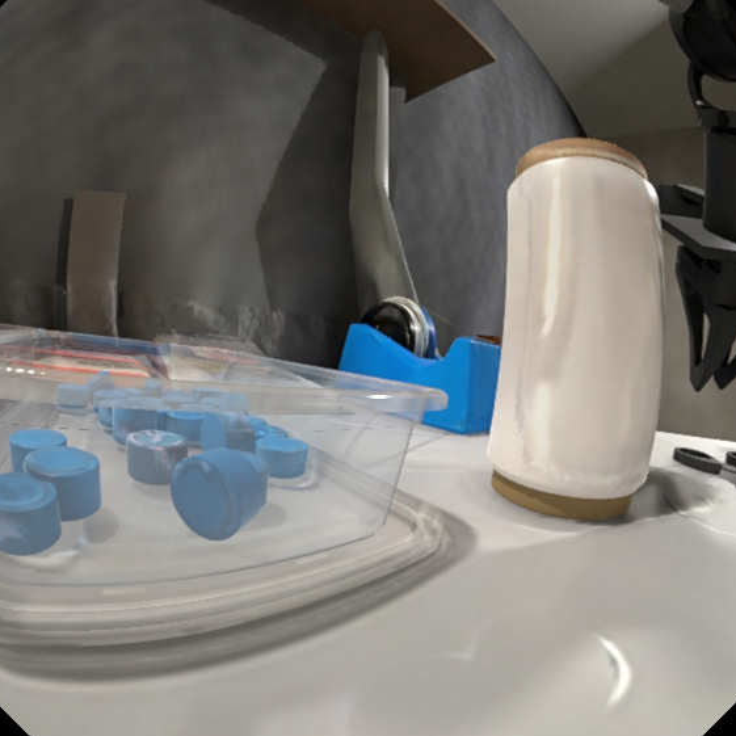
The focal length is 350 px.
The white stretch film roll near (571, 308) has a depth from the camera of 0.097 m.
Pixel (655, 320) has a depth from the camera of 0.089 m.
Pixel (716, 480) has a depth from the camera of 0.119 m.
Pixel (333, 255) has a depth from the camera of 0.550 m.
